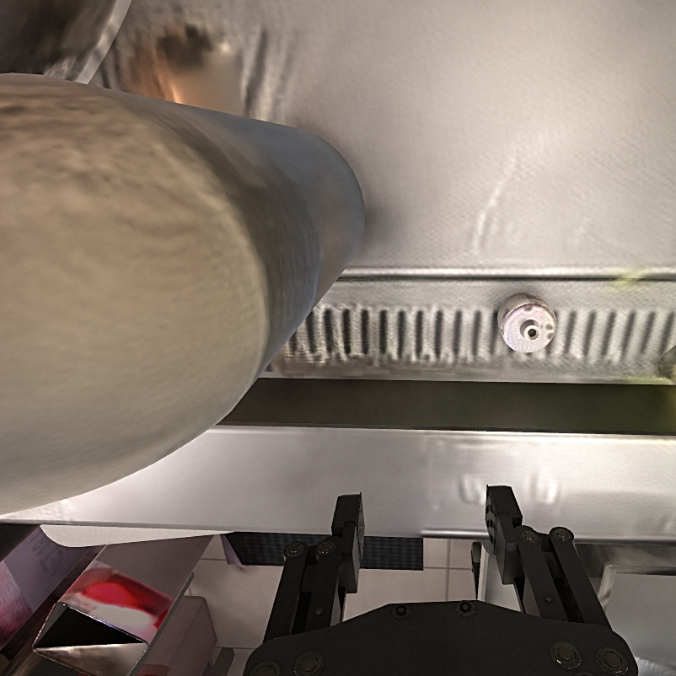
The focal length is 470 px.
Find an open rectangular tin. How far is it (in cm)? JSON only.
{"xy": [97, 650], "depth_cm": 105.8}
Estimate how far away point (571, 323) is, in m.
0.302
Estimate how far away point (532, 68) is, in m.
0.242
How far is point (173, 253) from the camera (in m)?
0.085
